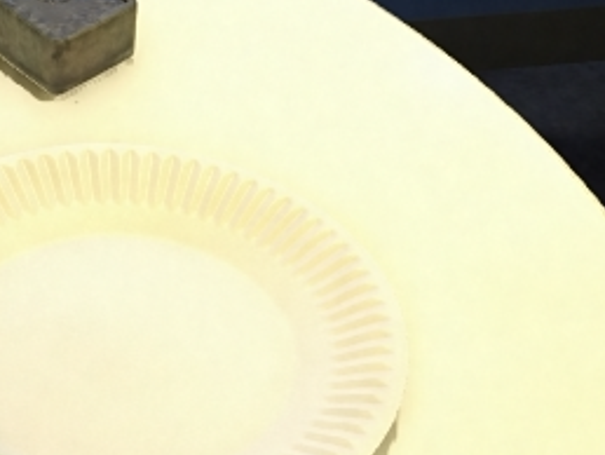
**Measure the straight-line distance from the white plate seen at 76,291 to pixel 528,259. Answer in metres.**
0.19 m.

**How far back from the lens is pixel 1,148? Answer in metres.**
1.31 m.

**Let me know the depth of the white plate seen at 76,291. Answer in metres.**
1.25 m.

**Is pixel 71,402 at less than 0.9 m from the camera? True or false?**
False.

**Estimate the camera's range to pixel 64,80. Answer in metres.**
1.34 m.

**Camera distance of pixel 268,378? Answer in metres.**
1.22 m.

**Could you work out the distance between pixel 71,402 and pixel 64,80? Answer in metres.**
0.19 m.

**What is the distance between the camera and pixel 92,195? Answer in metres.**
1.28 m.

